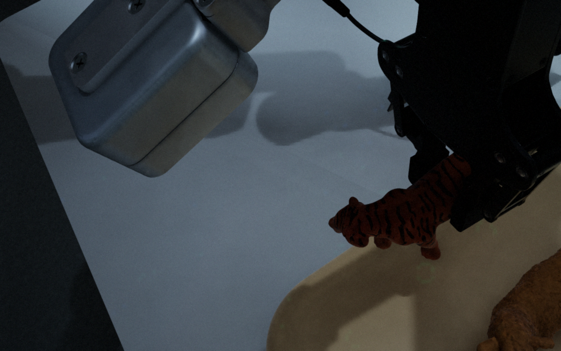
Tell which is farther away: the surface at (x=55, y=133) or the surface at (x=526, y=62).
The surface at (x=55, y=133).
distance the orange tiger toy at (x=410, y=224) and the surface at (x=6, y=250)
148.6 centimeters.
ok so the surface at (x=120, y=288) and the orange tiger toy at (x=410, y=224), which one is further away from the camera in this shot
The surface at (x=120, y=288).
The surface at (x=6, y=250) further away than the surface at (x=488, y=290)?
Yes.
